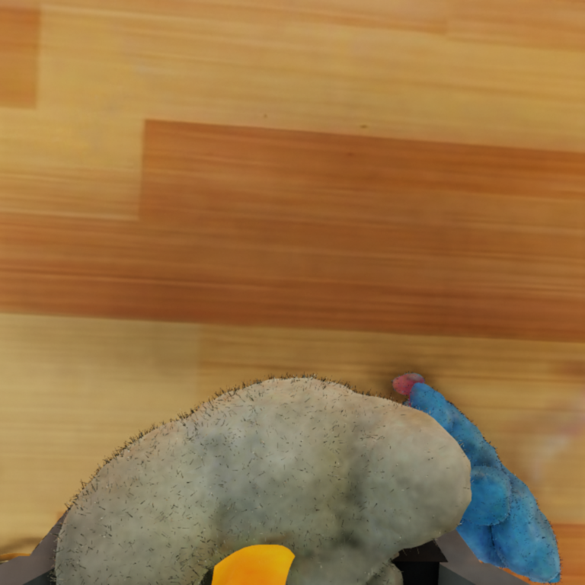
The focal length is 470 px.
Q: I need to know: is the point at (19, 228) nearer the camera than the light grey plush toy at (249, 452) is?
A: no
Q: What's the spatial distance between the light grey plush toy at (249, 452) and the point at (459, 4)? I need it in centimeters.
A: ~15.1 cm
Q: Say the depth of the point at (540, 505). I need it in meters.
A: The camera is 0.155 m from the point at (540, 505).
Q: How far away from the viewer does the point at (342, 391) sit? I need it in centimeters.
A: It's about 6.8 cm away.
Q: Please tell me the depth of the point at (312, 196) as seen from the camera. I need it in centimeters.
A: Its depth is about 14.6 cm.
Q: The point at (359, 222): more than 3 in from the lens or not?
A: yes
